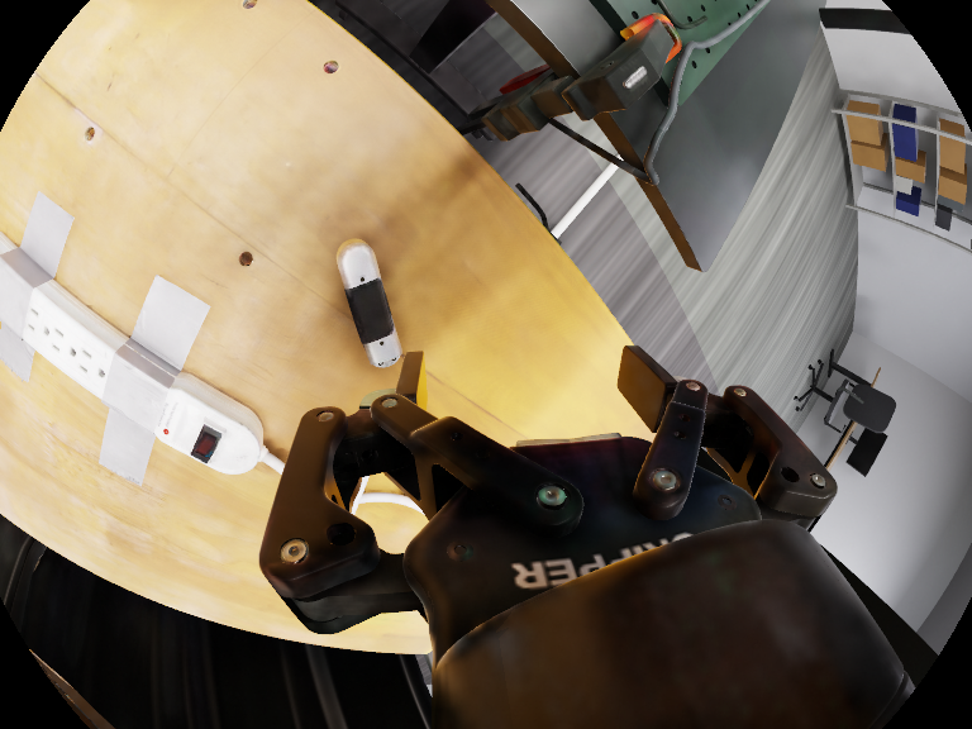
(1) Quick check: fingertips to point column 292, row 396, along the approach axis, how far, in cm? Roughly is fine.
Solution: 7
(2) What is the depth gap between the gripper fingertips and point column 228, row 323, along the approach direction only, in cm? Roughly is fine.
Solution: 6
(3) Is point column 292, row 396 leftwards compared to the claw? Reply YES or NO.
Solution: YES
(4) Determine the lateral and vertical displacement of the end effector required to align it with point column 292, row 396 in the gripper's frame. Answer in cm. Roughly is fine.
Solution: left 15, then down 6
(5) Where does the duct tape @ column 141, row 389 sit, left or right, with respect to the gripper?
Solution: left
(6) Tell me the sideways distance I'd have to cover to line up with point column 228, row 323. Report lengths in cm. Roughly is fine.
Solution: left 18
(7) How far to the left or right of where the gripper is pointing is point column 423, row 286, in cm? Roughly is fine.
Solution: left 5
